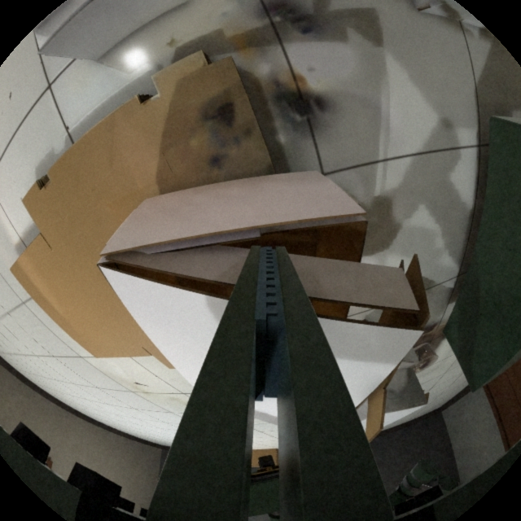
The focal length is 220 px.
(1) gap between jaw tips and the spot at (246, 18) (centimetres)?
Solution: 28.2
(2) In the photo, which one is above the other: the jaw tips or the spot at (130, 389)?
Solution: the jaw tips
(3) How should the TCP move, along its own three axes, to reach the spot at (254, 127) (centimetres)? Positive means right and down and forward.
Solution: -1.2, -9.3, 14.5
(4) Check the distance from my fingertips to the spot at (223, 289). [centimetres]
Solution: 21.9
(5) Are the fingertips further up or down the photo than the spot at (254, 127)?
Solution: down
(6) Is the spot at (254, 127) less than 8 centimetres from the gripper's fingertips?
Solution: no
